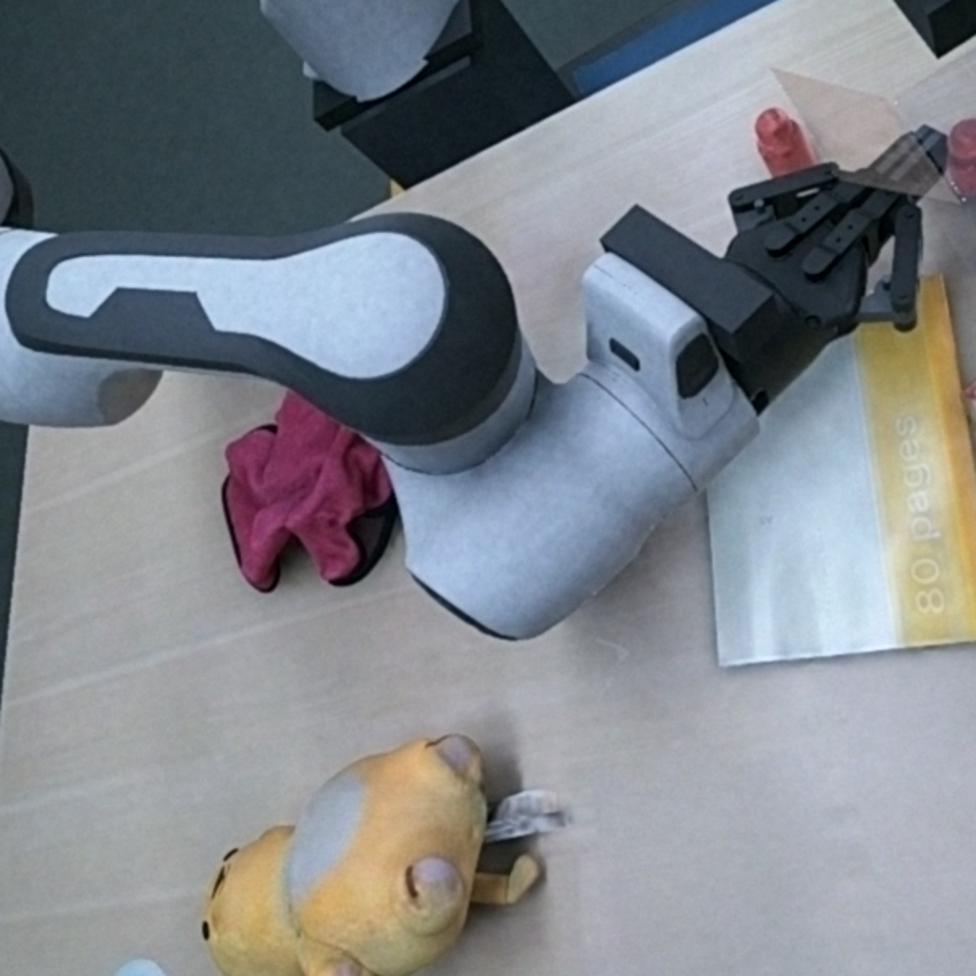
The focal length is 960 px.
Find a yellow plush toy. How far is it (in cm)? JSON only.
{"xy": [396, 855], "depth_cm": 51.2}
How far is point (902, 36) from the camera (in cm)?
60.6
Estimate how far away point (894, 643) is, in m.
0.498
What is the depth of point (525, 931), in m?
0.563
